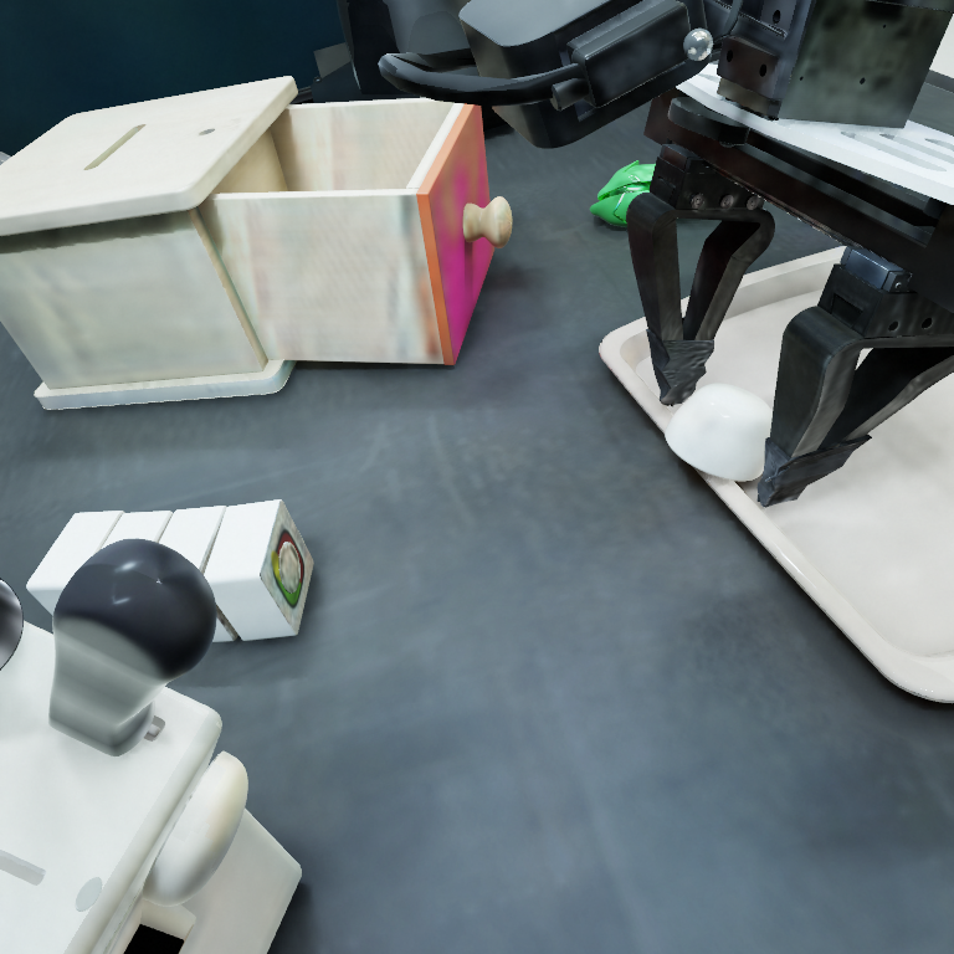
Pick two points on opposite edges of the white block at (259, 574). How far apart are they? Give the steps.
Physical span ≈ 4.9 cm
Edge pixels: (250, 503), (267, 638)
Span in pixels = √((267 - 250)² + (638 - 503)²) = 136 px
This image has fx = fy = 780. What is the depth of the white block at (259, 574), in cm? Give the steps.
Distance from the camera = focal length · physical span / span in pixels = 780 · 4.9 / 136 = 28.1 cm
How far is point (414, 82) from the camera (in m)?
0.171
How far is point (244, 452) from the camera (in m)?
0.374
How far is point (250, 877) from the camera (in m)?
0.193
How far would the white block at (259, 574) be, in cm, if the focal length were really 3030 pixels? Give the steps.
Distance from the camera = focal length · physical span / span in pixels = 3030 · 4.9 / 136 = 109.2 cm
